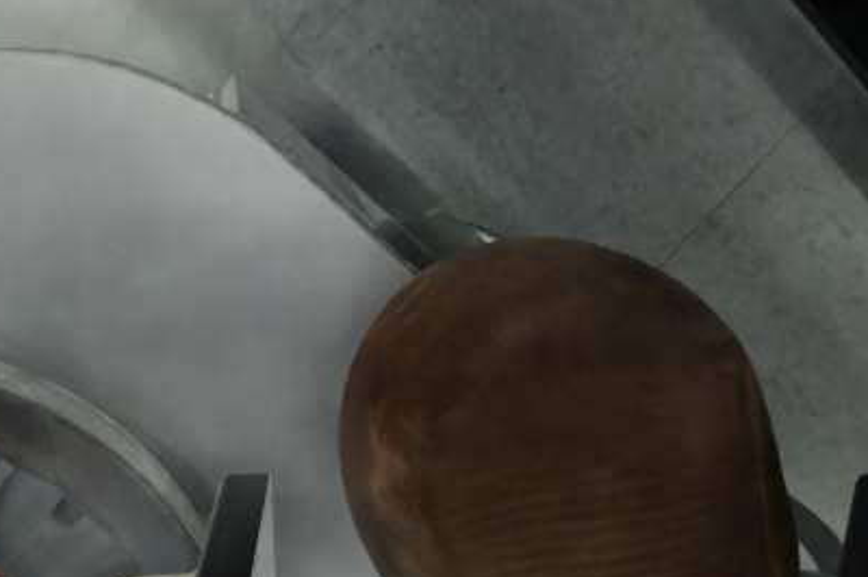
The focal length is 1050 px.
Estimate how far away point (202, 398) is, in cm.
20.0
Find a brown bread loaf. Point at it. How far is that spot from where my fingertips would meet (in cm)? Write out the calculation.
Where the fingertips would meet: at (539, 493), depth ≈ 17.1 cm
Brown bread loaf: at (565, 447), depth ≈ 13.9 cm
Forward = object depth - fingertip depth = 13.9 - 17.1 = -3.2 cm
Right of the fingertips ≈ -0.2 cm
Down from the fingertips ≈ -0.8 cm
Distance = √(forward² + right² + down²) = √((-3.2)² + (-0.2)² + (-0.8)²) = 3.3 cm
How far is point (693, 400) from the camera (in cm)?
14.0
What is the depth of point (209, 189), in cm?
18.7
